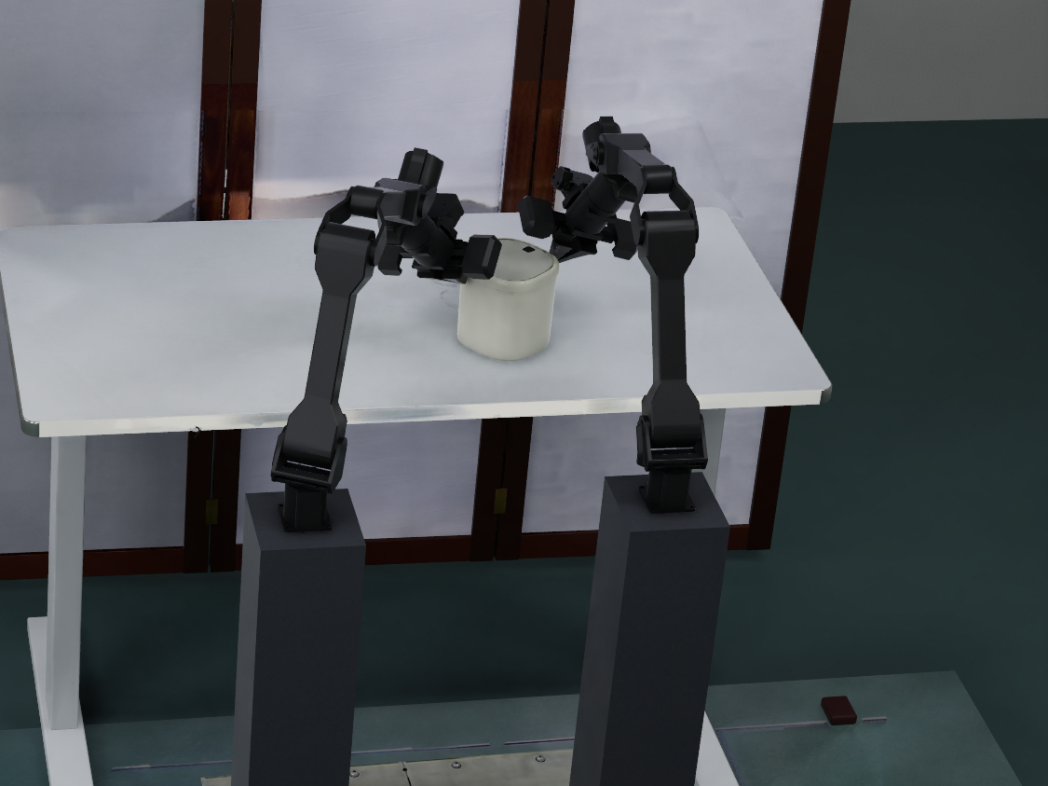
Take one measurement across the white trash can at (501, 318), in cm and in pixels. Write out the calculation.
Actual span ≈ 13.8 cm
Opposite edges: (458, 318), (552, 318)
Apparent span = 552 − 458 = 94 px
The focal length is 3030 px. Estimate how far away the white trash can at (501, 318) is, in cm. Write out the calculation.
Depth = focal length × actual span / apparent span = 3030 × 13.8 / 94 = 444.8 cm
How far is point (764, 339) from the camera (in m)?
4.557
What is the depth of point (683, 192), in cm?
412.3
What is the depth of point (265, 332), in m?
4.464
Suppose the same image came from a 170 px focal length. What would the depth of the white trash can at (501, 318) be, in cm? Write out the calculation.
Depth = focal length × actual span / apparent span = 170 × 13.8 / 94 = 25.0 cm
